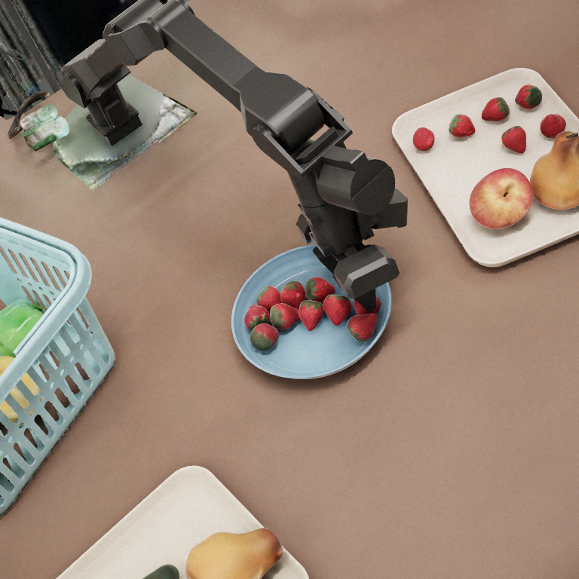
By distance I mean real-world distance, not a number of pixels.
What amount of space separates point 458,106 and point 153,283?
491mm

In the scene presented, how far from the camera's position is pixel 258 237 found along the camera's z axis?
1249mm

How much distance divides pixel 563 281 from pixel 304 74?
0.553m

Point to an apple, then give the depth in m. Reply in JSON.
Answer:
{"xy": [489, 200], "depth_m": 1.121}

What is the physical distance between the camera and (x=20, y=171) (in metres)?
1.450

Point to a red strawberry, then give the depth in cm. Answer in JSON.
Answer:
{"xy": [427, 137], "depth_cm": 124.7}

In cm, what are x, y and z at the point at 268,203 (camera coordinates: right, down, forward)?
(-3.0, -11.8, 128.3)

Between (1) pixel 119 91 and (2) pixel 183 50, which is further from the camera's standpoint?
(1) pixel 119 91

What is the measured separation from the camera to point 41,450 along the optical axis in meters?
1.120

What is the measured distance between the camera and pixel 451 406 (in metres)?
1.030

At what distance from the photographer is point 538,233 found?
1.138 meters

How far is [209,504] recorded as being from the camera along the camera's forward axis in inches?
40.27

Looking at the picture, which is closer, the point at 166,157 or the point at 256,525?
the point at 256,525

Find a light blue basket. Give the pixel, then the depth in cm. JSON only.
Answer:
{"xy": [50, 336], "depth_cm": 100.6}

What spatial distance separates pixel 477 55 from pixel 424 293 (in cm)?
43.4

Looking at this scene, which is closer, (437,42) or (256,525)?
(256,525)

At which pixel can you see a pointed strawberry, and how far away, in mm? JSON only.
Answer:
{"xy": [532, 96], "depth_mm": 1243}

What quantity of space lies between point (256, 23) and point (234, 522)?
0.873 metres

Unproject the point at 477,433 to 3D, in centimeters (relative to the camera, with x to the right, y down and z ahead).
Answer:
(20.3, 15.6, 100.3)

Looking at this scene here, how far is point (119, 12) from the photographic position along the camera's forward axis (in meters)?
2.370

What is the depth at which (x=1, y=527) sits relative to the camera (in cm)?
107.3
